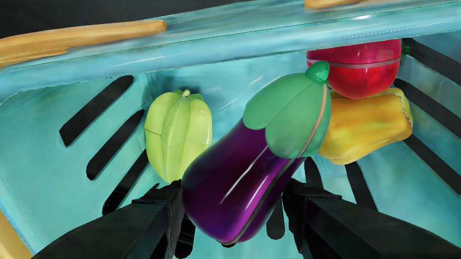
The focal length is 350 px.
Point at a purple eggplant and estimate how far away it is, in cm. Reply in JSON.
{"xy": [265, 141], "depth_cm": 11.8}
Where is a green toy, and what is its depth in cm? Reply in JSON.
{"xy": [183, 124], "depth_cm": 23.7}
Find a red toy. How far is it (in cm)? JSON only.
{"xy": [350, 83], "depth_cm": 19.5}
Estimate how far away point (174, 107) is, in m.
0.233
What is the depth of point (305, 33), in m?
0.104
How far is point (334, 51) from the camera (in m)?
0.194
